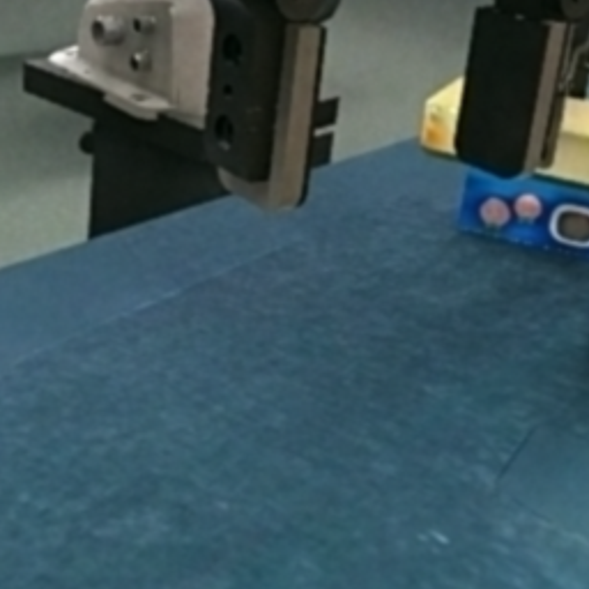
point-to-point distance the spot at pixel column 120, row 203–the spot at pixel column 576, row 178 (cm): 48.1
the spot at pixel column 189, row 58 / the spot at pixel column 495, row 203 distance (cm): 25.9
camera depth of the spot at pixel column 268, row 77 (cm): 21.7
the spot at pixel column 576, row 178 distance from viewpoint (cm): 56.3
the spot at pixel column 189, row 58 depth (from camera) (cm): 87.0
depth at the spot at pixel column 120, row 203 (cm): 95.5
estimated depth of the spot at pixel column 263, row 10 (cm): 21.0
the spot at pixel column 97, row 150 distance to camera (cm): 95.5
